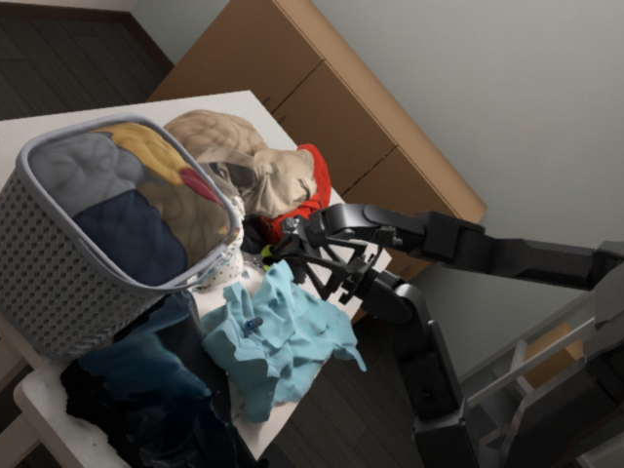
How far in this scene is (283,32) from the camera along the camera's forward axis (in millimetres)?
2676

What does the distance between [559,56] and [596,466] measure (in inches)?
65.00

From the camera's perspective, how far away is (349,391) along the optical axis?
2840 mm

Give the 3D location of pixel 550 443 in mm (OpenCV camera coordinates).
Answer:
(372, 326, 1069)

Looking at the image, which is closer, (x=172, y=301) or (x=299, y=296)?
(x=172, y=301)

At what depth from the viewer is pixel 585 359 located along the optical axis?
3.446 ft

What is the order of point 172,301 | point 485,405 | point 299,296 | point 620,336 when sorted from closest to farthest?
point 620,336 → point 172,301 → point 299,296 → point 485,405

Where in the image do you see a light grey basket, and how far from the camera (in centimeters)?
(101, 330), 94.9 centimeters

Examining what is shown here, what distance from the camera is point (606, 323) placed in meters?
1.097

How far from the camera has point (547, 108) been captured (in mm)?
2831

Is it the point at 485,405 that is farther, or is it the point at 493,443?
the point at 485,405

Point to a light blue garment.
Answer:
(236, 348)

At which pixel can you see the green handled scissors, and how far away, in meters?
(259, 256), 1.511 meters

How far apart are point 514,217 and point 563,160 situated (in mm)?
318

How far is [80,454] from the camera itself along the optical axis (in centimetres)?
93.0

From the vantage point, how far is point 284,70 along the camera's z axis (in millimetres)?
2713

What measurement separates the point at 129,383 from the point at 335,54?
80.67 inches

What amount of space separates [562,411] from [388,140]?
1.696 metres

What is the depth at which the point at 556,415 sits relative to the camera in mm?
1057

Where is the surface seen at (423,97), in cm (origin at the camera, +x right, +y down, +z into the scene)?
(48.7, -59.8, 300.8)
